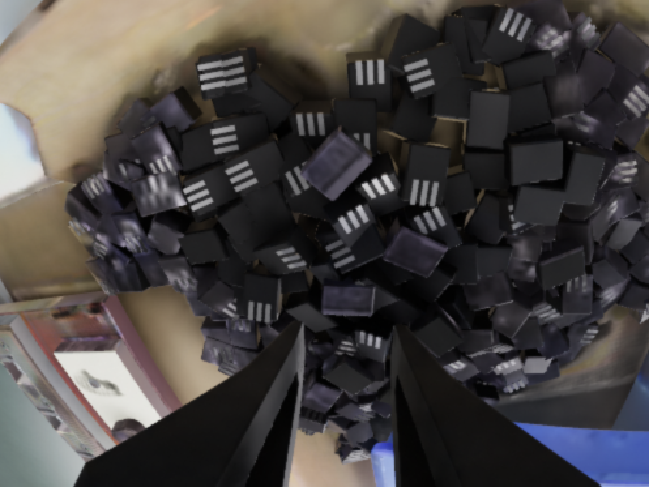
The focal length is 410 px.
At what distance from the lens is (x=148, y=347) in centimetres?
18.3

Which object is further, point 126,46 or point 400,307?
point 400,307

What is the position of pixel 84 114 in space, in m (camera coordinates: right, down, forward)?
(-0.088, -0.047, 0.126)

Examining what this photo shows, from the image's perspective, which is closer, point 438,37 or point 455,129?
point 438,37

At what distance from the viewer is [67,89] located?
4.65 inches

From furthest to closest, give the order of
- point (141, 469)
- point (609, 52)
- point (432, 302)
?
point (432, 302)
point (609, 52)
point (141, 469)

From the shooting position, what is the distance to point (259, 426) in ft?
0.211

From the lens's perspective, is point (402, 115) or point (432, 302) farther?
point (432, 302)

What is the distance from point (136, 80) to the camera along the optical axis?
12.0 cm

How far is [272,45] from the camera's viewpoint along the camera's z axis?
11.3 cm

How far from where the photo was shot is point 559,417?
0.195 metres

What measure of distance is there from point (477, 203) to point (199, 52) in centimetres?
9.9

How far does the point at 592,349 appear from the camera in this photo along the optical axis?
0.168 meters

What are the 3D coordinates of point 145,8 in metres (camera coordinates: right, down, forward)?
(-0.053, -0.068, 0.098)

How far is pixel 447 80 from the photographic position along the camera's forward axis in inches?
4.12

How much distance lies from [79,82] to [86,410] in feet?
0.602

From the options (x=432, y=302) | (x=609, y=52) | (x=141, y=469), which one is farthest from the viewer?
(x=432, y=302)

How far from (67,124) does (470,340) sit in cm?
17.4

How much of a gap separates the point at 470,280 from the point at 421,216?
33 millimetres

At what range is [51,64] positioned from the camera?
0.341 feet

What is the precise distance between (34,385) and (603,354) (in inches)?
12.12

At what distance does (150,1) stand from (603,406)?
29.0 cm

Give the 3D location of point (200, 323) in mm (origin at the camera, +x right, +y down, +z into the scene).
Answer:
(-55, 35, 172)
